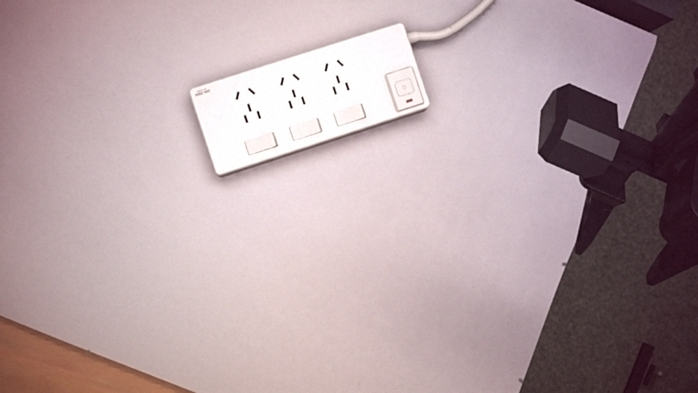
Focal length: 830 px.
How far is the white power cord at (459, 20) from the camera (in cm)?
86.3
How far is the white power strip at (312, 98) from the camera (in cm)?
79.3
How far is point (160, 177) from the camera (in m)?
0.805
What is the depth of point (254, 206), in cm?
81.1
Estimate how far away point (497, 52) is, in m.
0.835
